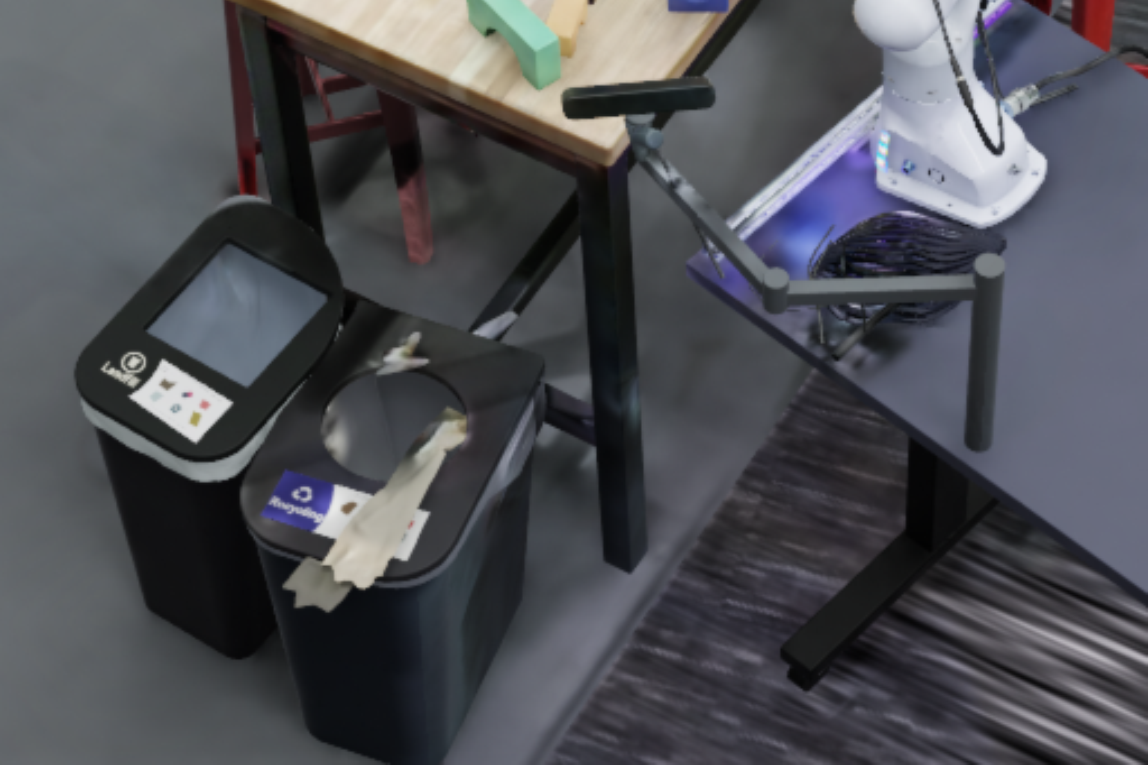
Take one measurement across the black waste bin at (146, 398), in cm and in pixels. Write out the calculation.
True size: about 64.3 cm
Opposite edges: (151, 612), (239, 195)
Size in the image = sqrt((239 - 151)^2 + (612 - 195)^2) = 426 px
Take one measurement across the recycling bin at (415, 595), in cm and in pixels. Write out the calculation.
True size: about 64.4 cm
Opposite edges: (354, 753), (410, 314)
Size in the image = sqrt((410 - 354)^2 + (753 - 314)^2) = 443 px
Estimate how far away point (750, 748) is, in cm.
498.0
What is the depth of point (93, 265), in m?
5.62
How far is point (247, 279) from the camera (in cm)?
506.6
